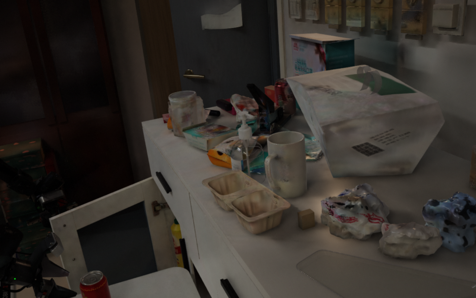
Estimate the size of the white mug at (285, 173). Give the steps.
True span ~ 14.3 cm
Edges: (283, 131), (287, 198)
Span in pixels = sqrt((287 - 283)**2 + (198 - 131)**2) = 67 px
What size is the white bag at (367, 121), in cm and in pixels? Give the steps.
True span ~ 27.4 cm
Edges: (311, 130), (441, 110)
Span in pixels = sqrt((441 - 311)**2 + (130 - 110)**2) = 132 px
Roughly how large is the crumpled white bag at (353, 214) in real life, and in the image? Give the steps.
True span ~ 10.6 cm
Edges: (328, 226), (383, 201)
Span in pixels = sqrt((383 - 328)**2 + (226 - 201)**2) = 60 px
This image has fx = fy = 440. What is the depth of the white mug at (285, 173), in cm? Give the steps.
Depth = focal length * true span / span in pixels = 440 * 14.3 / 67 = 93.9 cm
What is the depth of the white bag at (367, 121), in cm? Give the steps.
Depth = focal length * true span / span in pixels = 440 * 27.4 / 132 = 91.3 cm
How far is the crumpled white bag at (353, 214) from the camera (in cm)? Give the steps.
Depth = focal length * true span / span in pixels = 440 * 10.6 / 60 = 77.7 cm
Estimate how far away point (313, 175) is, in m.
1.009
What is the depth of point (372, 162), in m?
0.943
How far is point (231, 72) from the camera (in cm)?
217.3
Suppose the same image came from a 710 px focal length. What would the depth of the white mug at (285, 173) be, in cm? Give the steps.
Depth = focal length * true span / span in pixels = 710 * 14.3 / 67 = 151.5 cm
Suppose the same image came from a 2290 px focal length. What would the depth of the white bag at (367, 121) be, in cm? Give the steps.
Depth = focal length * true span / span in pixels = 2290 * 27.4 / 132 = 475.3 cm
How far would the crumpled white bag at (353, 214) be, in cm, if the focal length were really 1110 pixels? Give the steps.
Depth = focal length * true span / span in pixels = 1110 * 10.6 / 60 = 196.1 cm
